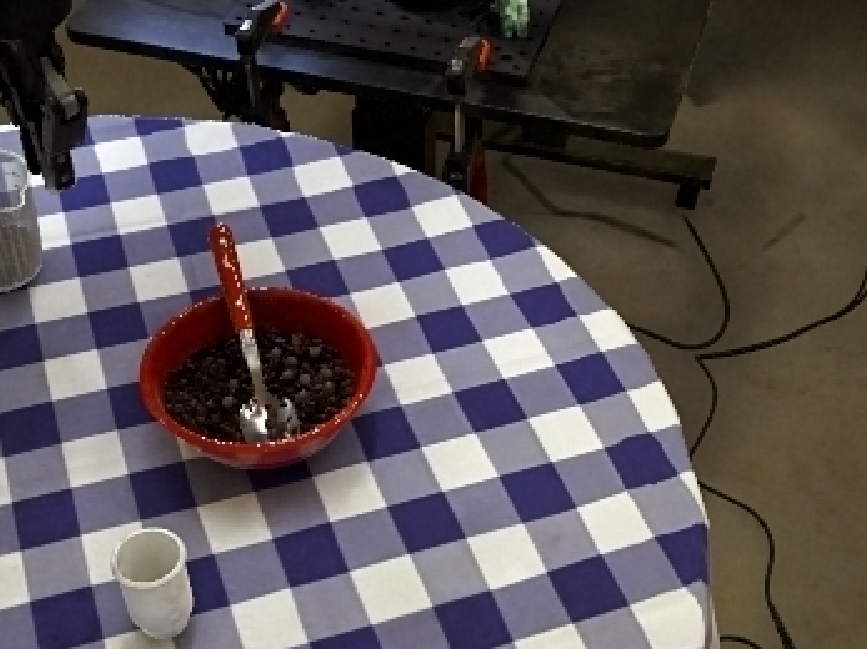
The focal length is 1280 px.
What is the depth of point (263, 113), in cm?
122.6
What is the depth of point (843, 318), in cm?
210.0
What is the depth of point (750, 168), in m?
2.357
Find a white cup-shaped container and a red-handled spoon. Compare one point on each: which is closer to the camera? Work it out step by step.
White cup-shaped container: at (153, 567), depth ~ 80.1 cm
Red-handled spoon: at (236, 305), depth ~ 92.1 cm
Comparison: 80.1 < 92.1
Closer: white cup-shaped container
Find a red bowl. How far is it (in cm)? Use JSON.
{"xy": [291, 315], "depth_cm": 94.5}
